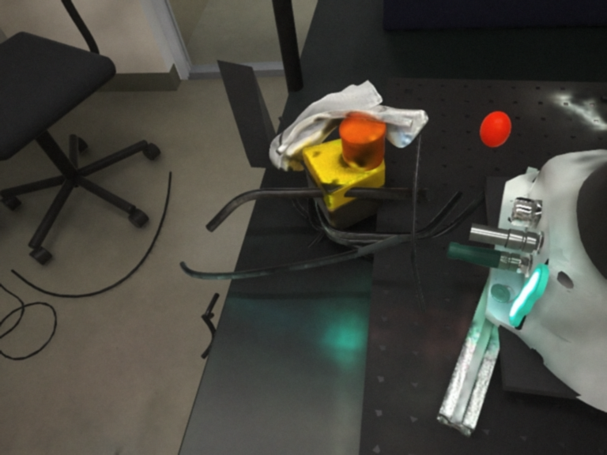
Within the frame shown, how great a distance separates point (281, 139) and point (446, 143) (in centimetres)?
18.0

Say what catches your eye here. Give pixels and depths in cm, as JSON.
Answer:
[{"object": "white cloth", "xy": [314, 130], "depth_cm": 42.3}, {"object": "cable", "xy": [228, 276], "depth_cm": 40.5}, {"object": "office chair", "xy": [55, 84], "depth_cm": 124.3}, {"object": "emergency stop box", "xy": [365, 142], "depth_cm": 37.3}]

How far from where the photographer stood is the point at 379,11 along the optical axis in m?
0.725

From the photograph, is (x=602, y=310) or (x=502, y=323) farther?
(x=502, y=323)

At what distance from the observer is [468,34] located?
65.6cm

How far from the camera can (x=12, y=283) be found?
148.4 cm

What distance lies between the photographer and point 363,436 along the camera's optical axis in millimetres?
329

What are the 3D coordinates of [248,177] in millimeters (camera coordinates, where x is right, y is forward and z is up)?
(-204, 1651, 187)

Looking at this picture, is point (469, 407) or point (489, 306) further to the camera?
point (489, 306)

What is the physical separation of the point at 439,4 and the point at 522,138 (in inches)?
11.09

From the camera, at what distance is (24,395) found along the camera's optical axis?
4.072ft

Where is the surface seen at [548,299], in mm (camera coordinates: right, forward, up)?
(161, 290, -47)

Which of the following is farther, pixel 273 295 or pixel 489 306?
pixel 273 295

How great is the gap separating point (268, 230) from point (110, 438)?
0.972 metres

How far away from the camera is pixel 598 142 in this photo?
0.462 meters

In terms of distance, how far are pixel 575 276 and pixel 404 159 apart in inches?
9.42

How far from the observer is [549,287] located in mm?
285

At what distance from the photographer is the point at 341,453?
33.9cm
